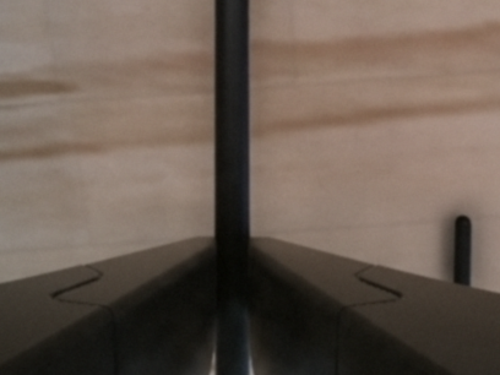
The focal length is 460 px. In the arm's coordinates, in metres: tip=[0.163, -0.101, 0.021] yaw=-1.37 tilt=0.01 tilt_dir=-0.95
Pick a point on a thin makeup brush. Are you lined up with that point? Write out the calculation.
Thin makeup brush: pixel (460, 227)
Spot straight below the gripper: (234, 176)
Offset right in the image ≈ 0.064 m
Offset up in the image ≈ -0.014 m
Image right, in the arm's axes = (cos(yaw), sin(yaw)) = (cos(-1.37), sin(-1.37)) = (0.199, -0.980)
Image up, in the arm's axes = (-sin(yaw), cos(yaw)) = (0.980, 0.199)
Move = offset right * image right + offset up * image up = 0.064 * (0.199, -0.980) + (-0.014) * (0.980, 0.199) = (-0.001, -0.066) m
Goal = tip + move = (0.163, -0.101) + (-0.001, -0.066) = (0.162, -0.167) m
Length of the move = sqrt((-0.001)^2 + (-0.066)^2) = 0.066 m
Lined up (within 0.02 m)? 0.066 >= 0.02, so no
